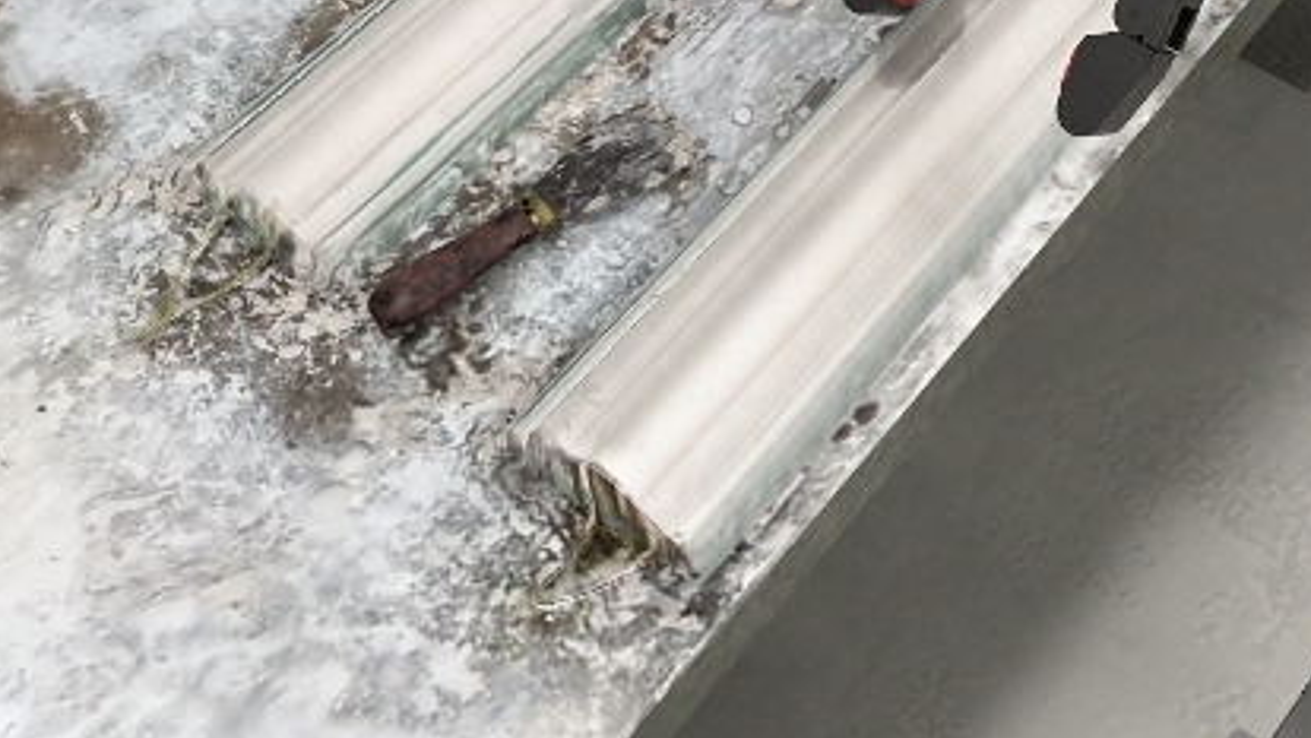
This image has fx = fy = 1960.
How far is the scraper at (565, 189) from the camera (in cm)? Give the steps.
Actual span ≈ 19.7 cm
Edges: (367, 309), (680, 121)
Span in the image = sqrt((680 - 367)^2 + (309 - 121)^2) = 365 px
Depth = focal length * actual span / span in the image = 1960 * 19.7 / 365 = 105.8 cm
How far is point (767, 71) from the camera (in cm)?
111.0
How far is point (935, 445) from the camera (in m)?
1.93
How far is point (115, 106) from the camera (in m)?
1.10
